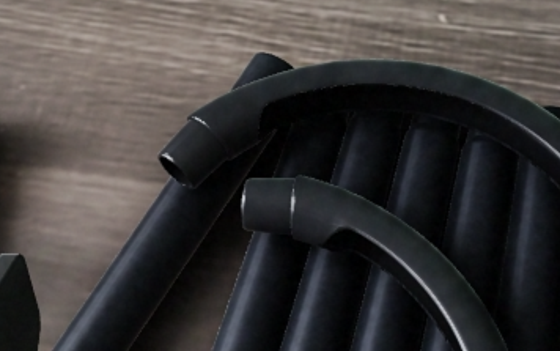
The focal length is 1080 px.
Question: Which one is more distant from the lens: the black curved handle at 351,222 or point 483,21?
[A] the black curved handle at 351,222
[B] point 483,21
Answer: B

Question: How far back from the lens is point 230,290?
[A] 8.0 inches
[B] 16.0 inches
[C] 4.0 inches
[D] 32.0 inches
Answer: B

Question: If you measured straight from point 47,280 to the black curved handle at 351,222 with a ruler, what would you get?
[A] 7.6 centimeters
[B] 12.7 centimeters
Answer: B

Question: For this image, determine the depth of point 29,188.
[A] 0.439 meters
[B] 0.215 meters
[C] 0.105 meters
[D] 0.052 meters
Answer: A

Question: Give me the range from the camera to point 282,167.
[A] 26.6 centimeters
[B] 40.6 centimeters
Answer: B

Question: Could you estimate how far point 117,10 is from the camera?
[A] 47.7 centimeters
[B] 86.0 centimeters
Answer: A

